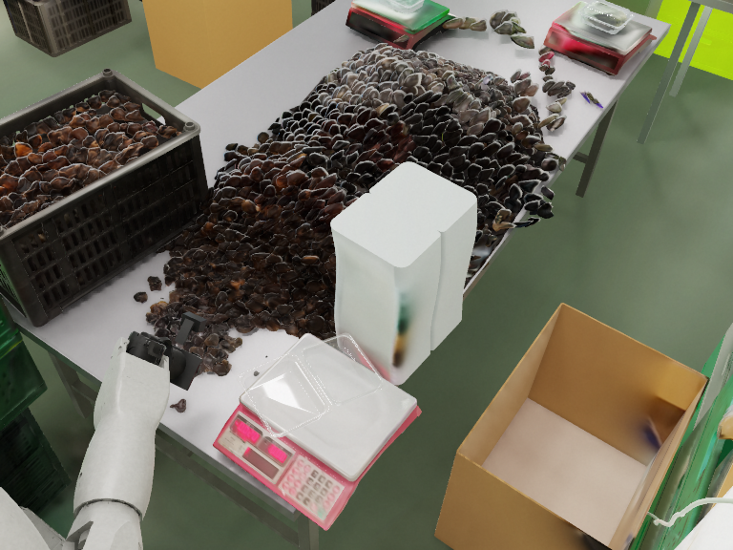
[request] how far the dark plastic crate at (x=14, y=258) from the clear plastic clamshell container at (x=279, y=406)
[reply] Around 0.66 m
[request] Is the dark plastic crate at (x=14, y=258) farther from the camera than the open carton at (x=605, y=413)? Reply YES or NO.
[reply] NO
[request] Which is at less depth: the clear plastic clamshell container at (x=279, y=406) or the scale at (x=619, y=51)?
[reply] The clear plastic clamshell container
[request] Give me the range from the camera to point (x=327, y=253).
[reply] Around 1.77 m
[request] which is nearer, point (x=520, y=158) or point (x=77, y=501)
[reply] Point (x=77, y=501)
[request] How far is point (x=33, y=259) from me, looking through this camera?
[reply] Around 1.59 m
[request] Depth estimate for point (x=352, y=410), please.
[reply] Around 1.45 m
